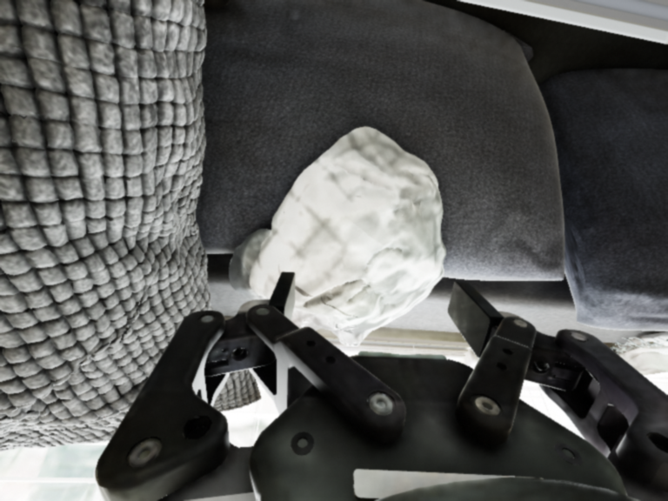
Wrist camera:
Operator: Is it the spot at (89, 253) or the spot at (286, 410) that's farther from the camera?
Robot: spot at (89, 253)
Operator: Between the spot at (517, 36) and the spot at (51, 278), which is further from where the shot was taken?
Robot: spot at (517, 36)
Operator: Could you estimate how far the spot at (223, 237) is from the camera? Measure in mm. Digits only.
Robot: 315
